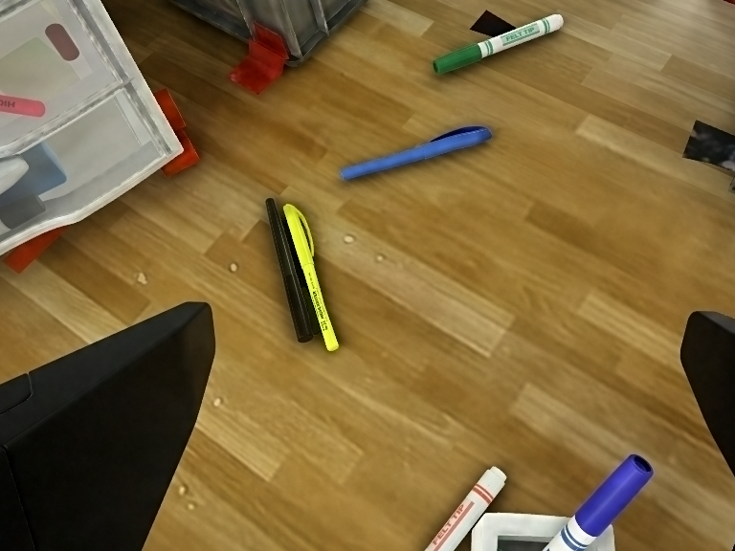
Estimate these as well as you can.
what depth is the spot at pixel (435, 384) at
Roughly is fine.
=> 18 inches
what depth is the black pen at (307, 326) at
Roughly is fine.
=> 18 inches
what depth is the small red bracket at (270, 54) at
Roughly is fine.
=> 24 inches
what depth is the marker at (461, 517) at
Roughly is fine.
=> 15 inches
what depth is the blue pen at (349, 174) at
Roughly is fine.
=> 21 inches
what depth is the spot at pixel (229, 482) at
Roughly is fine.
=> 17 inches
